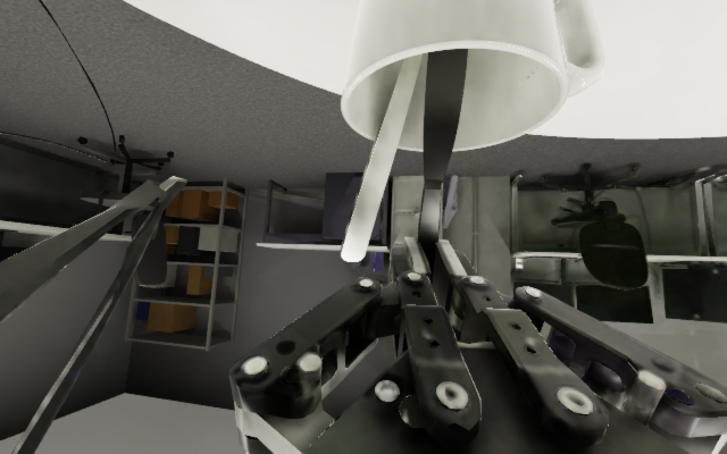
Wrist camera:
Query: I'm wondering how far the table knife near (444, 97) is from point (624, 129).
(1) 184 millimeters (2) 93 millimeters (3) 47 millimeters (4) 363 millimeters
Result: (4)
Query: What depth does the camera see the table knife near (444, 97) at?
(1) 145 millimeters (2) 69 millimeters (3) 638 millimeters (4) 304 millimeters
Result: (1)
Query: What's the z-distance of point (712, 439) from the camera?
(1) 17 millimeters (2) 77 millimeters (3) 37 millimeters
Result: (2)
